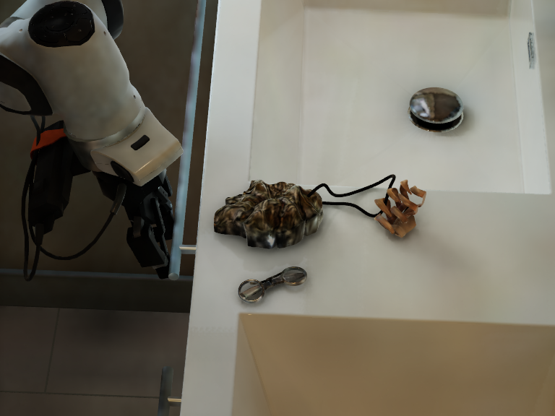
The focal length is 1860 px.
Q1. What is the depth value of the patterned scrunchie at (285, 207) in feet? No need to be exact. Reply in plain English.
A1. It's 6 ft away.

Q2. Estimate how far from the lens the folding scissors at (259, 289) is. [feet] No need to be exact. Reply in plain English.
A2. I'd say 6 ft.

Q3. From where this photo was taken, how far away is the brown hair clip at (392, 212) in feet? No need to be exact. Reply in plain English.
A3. Roughly 6 ft.

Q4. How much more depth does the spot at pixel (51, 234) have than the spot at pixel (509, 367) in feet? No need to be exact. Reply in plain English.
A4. Around 4 ft, I think.

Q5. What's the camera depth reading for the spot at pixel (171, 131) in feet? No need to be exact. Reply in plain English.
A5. I'd estimate 9 ft.

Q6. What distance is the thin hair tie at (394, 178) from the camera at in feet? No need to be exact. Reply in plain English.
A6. About 6 ft.

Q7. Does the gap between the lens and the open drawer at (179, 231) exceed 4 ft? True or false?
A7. true

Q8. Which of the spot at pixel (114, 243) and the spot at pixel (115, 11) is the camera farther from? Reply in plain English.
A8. The farther one is the spot at pixel (114, 243).

